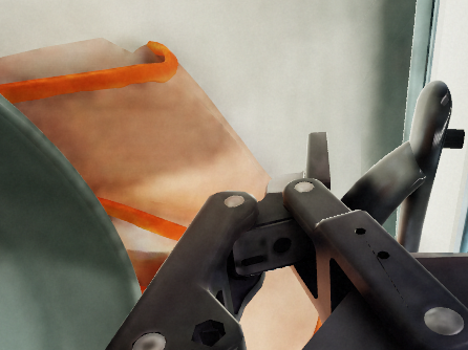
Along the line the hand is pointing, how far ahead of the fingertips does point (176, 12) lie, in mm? Around 9 millimetres.
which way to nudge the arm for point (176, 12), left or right Left.
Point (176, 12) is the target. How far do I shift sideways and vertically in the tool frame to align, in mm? Left by 82 millimetres, then up by 45 millimetres.
